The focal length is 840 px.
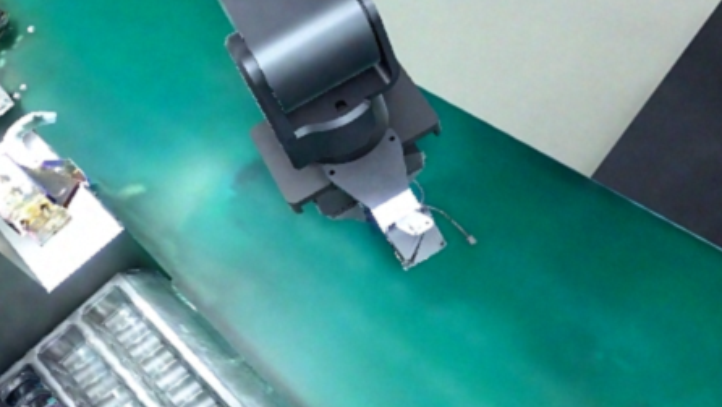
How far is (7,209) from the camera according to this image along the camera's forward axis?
53.9 centimetres

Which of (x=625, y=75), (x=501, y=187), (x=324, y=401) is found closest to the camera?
(x=324, y=401)

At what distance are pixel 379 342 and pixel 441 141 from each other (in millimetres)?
159

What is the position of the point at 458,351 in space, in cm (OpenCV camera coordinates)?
(6.2, 9.4, 53.3)

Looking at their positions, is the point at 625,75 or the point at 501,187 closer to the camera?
the point at 501,187

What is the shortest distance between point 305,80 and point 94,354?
0.253 meters

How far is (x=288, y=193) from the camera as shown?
48.7 cm

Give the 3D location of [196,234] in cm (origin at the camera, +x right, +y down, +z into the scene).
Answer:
(-11.9, 2.2, 61.8)

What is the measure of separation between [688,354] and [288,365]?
0.251 m

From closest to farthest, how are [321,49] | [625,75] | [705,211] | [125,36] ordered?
1. [321,49]
2. [125,36]
3. [705,211]
4. [625,75]

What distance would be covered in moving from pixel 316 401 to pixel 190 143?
237 millimetres

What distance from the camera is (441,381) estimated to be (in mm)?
526

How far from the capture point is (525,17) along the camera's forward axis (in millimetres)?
1620

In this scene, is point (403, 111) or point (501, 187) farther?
point (501, 187)

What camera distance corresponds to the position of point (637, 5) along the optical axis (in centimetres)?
157.9

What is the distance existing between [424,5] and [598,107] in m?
0.426

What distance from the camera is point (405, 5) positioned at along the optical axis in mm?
1697

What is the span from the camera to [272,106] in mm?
428

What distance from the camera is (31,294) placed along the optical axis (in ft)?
1.688

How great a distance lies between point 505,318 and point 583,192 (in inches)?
4.20

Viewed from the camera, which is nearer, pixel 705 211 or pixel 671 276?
pixel 671 276

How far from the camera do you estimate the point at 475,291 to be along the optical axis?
551 mm

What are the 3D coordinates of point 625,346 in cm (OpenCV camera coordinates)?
(16.4, 8.8, 51.3)
